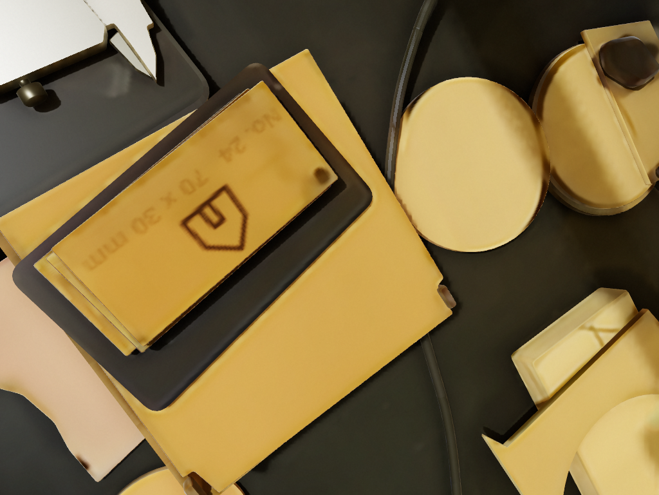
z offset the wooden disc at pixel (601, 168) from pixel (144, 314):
3.8 inches
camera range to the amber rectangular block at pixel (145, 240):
5.2 inches
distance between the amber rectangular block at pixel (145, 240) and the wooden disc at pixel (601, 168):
7.7 inches
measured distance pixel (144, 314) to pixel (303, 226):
2.0 inches
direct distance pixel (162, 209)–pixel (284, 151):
1.4 inches
